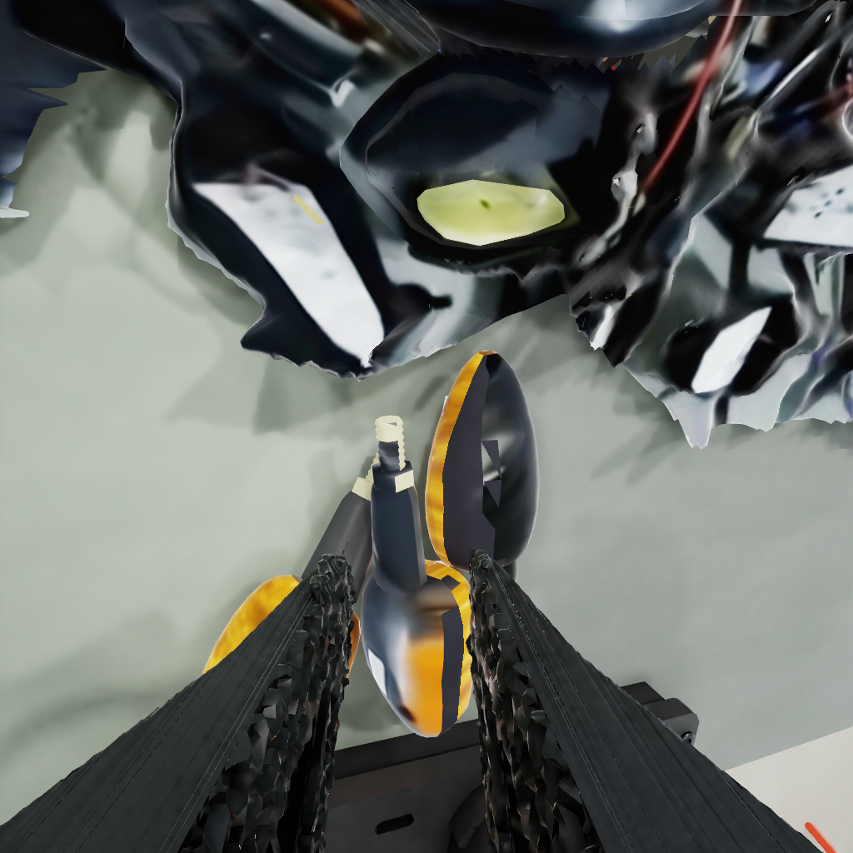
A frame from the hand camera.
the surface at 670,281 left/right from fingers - right by 3.9 inches
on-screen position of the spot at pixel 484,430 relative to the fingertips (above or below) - above
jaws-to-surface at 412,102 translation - right by 0.0 inches, then up by 3.3 inches, then forward by 3.1 inches
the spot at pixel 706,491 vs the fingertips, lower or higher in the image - higher
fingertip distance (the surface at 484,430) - 2.5 inches
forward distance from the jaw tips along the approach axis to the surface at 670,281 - 4.9 inches
